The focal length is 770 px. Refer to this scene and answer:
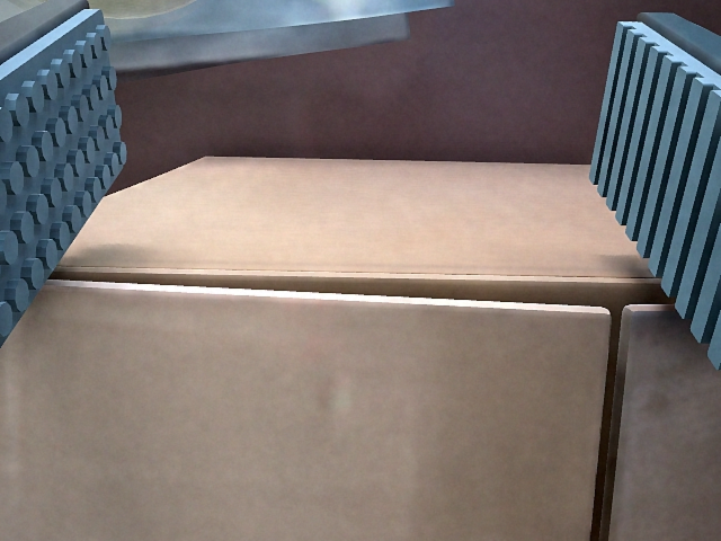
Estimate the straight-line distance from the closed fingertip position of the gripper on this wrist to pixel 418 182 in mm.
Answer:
106

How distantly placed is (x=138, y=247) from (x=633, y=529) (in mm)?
77

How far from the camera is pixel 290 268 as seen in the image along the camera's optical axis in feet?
0.330

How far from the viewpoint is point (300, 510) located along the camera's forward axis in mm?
95

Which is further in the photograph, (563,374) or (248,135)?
(248,135)

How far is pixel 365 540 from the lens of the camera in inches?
3.75

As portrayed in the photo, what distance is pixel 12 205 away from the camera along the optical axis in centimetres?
7.4

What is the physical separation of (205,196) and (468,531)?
0.104 meters

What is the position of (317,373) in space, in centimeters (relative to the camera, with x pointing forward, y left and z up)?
(9.1, 0.5, -1.2)

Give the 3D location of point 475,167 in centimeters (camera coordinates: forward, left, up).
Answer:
(26.8, -4.0, 3.6)

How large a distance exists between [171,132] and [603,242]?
0.666 feet

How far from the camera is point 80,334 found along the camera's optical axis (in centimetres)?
9.3

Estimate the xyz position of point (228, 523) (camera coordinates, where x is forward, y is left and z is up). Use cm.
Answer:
(9.7, 1.7, -3.2)

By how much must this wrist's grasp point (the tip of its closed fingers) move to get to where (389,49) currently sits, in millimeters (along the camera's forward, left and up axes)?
(174, -10, 55)

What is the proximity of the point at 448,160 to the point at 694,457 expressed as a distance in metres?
0.210

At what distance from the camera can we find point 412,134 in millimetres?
290

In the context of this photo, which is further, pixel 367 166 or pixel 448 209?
pixel 367 166

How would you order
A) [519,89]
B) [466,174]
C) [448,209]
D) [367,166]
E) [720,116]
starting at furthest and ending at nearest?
[519,89] > [367,166] > [466,174] > [448,209] > [720,116]

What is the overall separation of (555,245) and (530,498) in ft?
0.147

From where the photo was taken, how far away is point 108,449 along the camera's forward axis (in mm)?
96

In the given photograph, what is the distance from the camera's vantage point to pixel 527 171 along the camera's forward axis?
25.5 centimetres

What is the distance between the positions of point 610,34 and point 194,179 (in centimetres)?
16.9

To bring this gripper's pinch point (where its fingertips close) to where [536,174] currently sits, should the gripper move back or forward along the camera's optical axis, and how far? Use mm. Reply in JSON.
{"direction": "forward", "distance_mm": 138}

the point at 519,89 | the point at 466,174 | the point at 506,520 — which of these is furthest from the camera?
the point at 519,89

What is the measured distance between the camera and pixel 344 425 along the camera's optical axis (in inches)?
3.63

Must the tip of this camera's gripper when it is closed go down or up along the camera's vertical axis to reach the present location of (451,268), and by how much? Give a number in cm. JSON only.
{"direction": "down", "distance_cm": 2.6}
